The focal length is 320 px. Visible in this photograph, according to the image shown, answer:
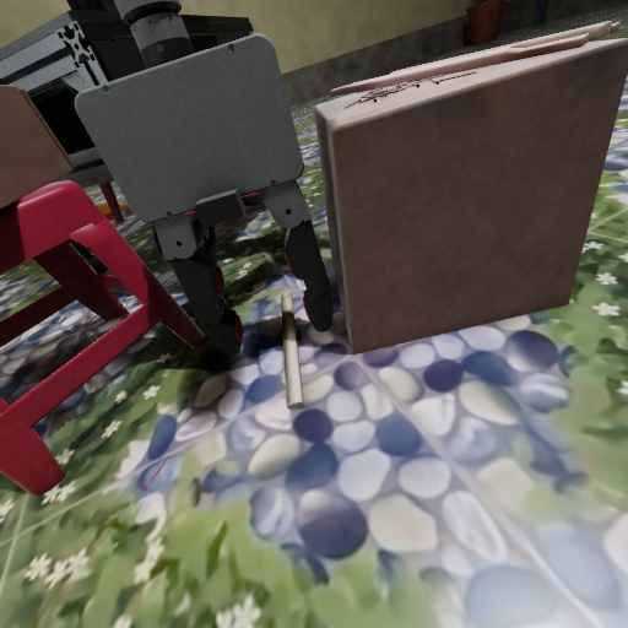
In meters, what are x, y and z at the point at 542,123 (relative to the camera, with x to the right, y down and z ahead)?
(0.191, -0.159, 0.266)

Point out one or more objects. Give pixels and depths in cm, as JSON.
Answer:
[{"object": "broad pale stick", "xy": [337, 91], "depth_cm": 46.0}, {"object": "brown wooden box", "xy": [406, 199], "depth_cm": 29.4}, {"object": "thin tan stick", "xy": [296, 400], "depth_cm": 35.8}, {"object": "red plastic stool", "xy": [43, 236], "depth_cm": 33.5}]

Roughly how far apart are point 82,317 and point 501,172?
0.79m

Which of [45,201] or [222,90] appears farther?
[45,201]

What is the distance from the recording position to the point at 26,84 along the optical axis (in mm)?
452

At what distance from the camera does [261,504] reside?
11.38 inches

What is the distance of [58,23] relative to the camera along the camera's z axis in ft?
1.28

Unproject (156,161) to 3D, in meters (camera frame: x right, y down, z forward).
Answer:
(-0.145, -0.141, 0.293)

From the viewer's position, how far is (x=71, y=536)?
12.23 inches

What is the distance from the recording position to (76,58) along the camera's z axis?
41.1 cm

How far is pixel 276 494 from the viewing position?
0.29m

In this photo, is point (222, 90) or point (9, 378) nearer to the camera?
point (222, 90)

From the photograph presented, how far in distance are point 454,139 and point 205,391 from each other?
391mm

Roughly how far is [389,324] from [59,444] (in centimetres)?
44.8

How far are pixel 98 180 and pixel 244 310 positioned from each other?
32.2 cm

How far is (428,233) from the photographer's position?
0.32m

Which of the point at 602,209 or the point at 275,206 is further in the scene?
the point at 602,209

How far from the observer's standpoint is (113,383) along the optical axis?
0.48 metres
